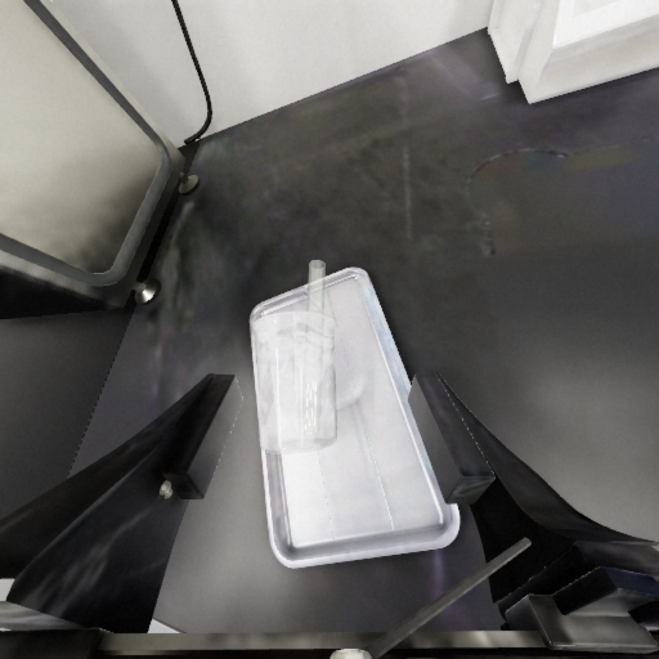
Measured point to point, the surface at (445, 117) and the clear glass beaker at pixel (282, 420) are 43.1 cm apart.
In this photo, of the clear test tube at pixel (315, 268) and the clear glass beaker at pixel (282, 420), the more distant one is the clear test tube.
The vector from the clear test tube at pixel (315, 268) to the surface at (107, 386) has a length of 35.3 cm.
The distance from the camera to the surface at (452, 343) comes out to 20.2 cm.
